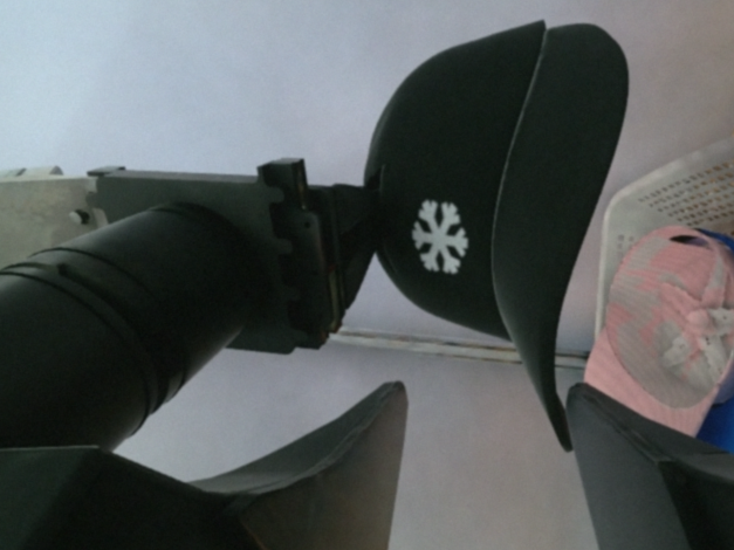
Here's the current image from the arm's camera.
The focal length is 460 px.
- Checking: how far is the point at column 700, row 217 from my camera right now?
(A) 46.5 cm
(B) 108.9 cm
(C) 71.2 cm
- (A) 46.5 cm
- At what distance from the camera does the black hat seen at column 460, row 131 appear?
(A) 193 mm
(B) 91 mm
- (A) 193 mm
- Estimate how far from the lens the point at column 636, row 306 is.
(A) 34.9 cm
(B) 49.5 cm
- (B) 49.5 cm
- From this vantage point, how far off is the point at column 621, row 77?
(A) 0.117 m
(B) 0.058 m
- (A) 0.117 m
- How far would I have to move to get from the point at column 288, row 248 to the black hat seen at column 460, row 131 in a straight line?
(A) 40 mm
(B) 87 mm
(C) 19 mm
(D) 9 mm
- (B) 87 mm
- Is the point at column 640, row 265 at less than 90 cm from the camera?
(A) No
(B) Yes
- (B) Yes
